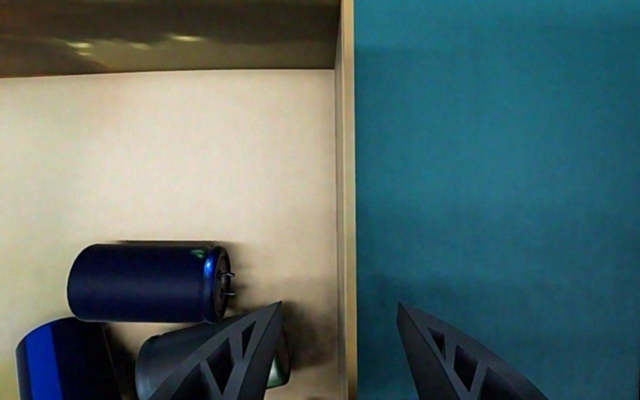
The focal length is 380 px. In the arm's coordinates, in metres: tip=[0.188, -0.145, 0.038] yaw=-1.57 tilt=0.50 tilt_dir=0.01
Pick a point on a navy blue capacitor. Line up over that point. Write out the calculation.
Navy blue capacitor: at (185, 270)
Spot straight below the gripper: (334, 308)
Error right in the picture ≈ -0.065 m
Error up in the picture ≈ 0.021 m
Picture right, in the arm's axes = (cos(yaw), sin(yaw)) = (cos(-1.57), sin(-1.57)) = (0.001, -1.000)
Picture up, in the arm's axes = (-sin(yaw), cos(yaw)) = (1.000, 0.001)
Move = error right × picture right + error up × picture up = -0.065 × (0.001, -1.000) + 0.021 × (1.000, 0.001) = (0.021, 0.065) m
Target = tip + move = (0.188, -0.145) + (0.021, 0.065) = (0.209, -0.080) m
Length of the move = √(0.021² + 0.065²) = 0.068 m
Lined up before moving (within 0.02 m)? 0.068 ≥ 0.02, so no
